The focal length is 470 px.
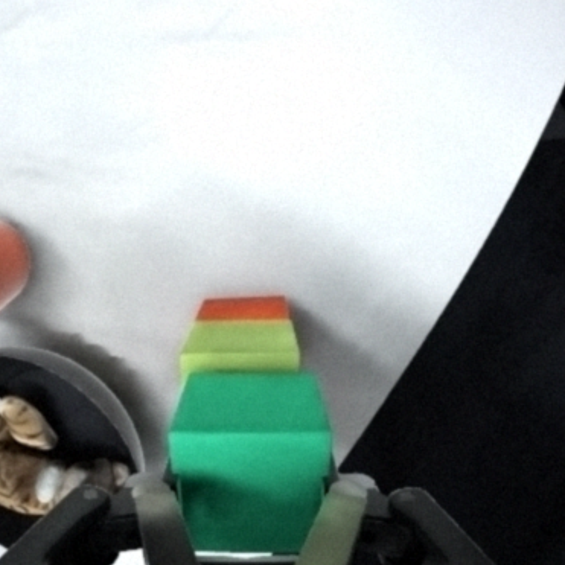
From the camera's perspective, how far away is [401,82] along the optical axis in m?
0.28

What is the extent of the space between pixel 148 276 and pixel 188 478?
0.580ft

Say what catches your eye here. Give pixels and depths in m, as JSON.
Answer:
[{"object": "plush tiger", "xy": [3, 425], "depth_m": 0.288}, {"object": "red cube", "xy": [252, 308], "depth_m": 0.270}, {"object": "emerald cube", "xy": [245, 430], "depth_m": 0.144}]

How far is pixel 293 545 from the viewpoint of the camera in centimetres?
15.2

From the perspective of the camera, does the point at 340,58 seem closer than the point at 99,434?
Yes

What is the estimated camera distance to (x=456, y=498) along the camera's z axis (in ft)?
0.96

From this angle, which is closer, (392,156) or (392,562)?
(392,562)

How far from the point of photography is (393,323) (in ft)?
1.02

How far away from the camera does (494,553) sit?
11.62 inches

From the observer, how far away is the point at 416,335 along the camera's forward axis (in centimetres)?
31.4

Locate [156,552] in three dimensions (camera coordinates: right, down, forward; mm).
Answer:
(-31, 66, 99)

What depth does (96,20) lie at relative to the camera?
0.848ft

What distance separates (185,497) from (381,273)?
20.3 cm

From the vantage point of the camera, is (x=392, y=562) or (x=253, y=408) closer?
(x=392, y=562)

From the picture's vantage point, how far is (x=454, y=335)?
1.254ft

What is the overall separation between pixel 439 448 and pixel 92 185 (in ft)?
1.01

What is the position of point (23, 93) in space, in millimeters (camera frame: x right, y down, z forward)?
(-173, -132, 265)

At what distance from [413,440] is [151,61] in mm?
348
